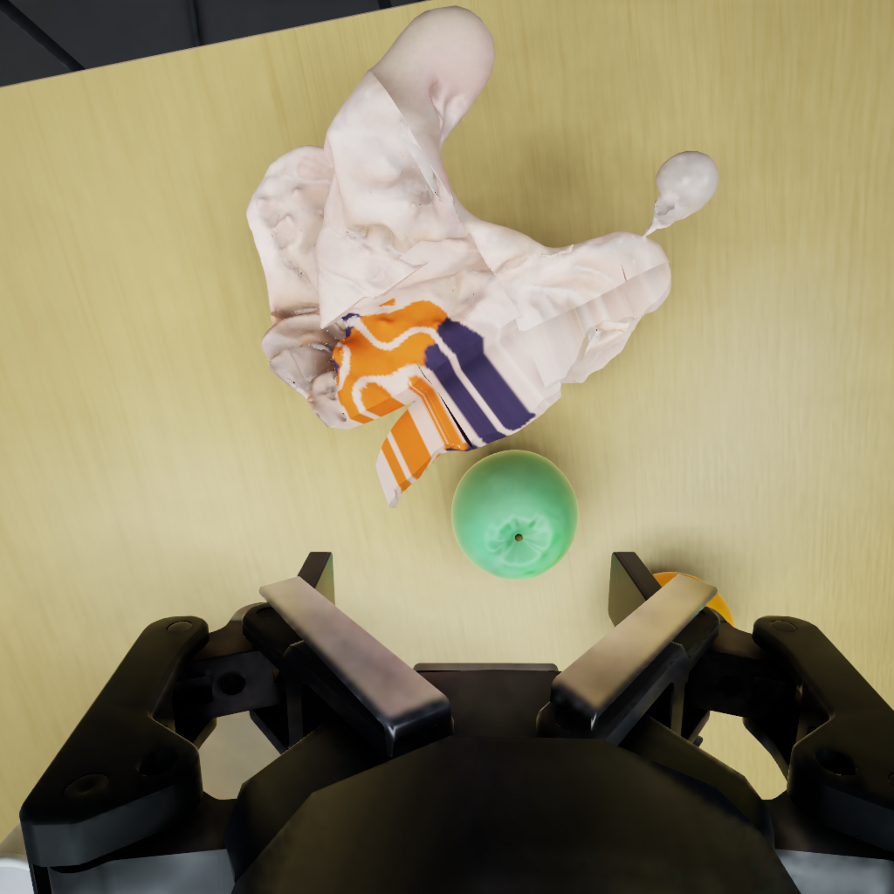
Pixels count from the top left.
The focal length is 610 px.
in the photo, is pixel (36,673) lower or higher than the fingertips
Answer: lower
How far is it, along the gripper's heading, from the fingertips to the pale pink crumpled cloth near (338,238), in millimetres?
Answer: 104 millimetres
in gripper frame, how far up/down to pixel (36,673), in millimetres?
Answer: 183 millimetres down
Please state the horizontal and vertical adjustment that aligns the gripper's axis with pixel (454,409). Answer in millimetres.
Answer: 4 millimetres to the left; 29 millimetres up
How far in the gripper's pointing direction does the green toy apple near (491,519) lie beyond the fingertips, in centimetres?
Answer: 14.1 centimetres
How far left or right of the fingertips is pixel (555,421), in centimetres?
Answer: 6.5 centimetres to the right
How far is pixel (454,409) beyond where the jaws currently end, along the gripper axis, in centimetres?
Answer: 13.7 centimetres
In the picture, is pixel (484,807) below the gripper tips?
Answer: yes
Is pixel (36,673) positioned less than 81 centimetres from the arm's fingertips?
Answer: yes
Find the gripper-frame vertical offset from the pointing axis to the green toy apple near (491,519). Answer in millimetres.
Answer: 35 millimetres down
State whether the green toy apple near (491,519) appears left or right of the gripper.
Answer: right
